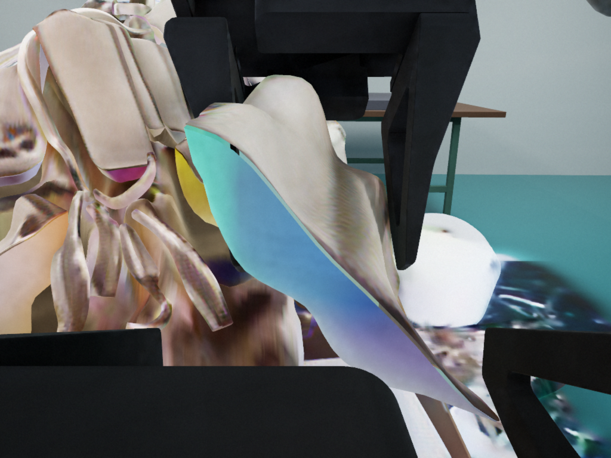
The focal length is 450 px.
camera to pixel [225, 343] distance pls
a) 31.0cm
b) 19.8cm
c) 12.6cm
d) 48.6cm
a) 31.0cm
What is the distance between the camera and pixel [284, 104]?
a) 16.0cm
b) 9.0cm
a) 16.0cm
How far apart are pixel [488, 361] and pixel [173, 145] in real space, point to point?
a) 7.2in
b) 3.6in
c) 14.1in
c) 14.1in
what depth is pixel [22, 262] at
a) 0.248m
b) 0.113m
a) 0.248m
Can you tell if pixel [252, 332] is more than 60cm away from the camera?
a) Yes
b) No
b) No
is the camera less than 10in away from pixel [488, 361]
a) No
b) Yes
b) Yes
